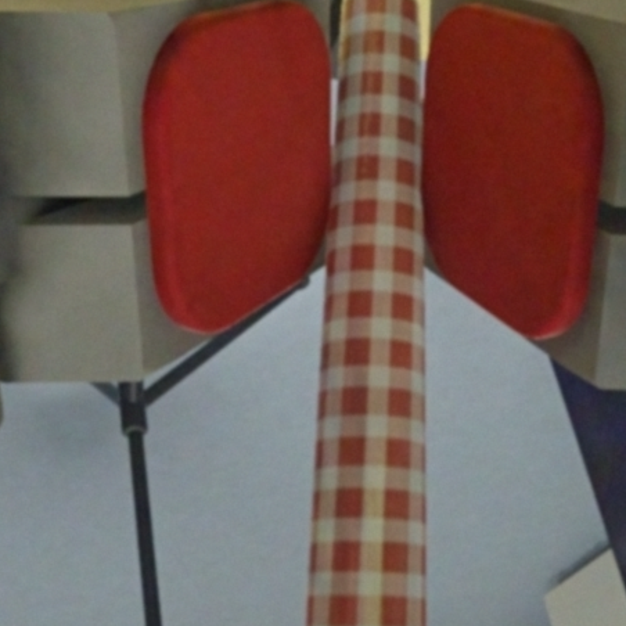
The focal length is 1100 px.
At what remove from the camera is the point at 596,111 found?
0.317 feet

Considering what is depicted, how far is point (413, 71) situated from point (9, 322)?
0.06 m

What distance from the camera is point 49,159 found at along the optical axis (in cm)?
9.9

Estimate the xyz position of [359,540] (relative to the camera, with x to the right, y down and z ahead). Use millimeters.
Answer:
(5, 23, 113)

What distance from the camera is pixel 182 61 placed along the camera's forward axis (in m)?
0.10

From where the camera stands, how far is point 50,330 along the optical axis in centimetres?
10.5

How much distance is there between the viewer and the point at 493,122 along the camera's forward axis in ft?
0.36

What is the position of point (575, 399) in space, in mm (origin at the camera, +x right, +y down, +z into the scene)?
(418, 138, 1723)

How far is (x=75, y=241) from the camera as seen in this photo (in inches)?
4.00

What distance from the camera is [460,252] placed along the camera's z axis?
12.1 cm

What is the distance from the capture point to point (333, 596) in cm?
11.1

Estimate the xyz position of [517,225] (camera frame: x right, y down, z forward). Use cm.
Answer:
(2.0, -0.9, 10.9)

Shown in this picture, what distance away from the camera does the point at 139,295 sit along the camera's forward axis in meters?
0.10

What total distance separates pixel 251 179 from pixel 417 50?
34 mm
